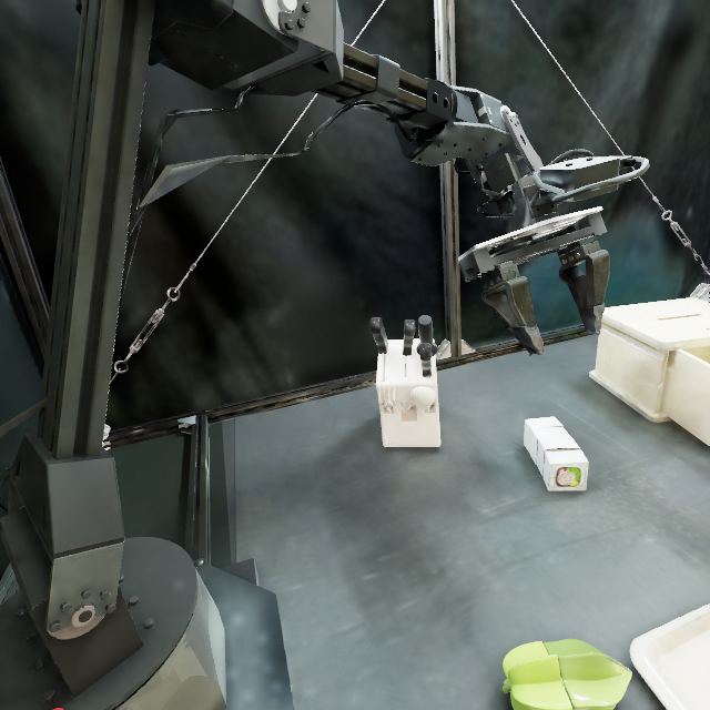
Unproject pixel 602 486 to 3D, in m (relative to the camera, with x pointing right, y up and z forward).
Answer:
(0.259, -0.137, 0.460)

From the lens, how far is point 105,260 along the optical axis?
0.211 meters

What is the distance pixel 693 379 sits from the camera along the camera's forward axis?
1.633 feet

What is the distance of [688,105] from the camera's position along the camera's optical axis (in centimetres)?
78.2

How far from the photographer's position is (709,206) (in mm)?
871

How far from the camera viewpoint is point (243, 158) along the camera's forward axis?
265 mm

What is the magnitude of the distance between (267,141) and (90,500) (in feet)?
1.741

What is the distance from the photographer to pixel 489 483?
0.483m

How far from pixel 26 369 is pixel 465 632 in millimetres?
564

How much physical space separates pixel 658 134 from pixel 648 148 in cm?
2.8

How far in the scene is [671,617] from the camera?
0.325 m

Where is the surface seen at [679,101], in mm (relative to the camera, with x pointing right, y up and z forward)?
(569, 445, 773)

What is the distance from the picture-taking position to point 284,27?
218 mm

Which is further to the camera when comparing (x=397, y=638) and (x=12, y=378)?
(x=12, y=378)

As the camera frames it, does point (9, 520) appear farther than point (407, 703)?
No

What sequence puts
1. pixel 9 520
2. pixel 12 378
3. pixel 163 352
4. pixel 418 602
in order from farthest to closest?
pixel 163 352 > pixel 12 378 > pixel 418 602 > pixel 9 520

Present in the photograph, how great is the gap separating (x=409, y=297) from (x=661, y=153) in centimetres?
53.9
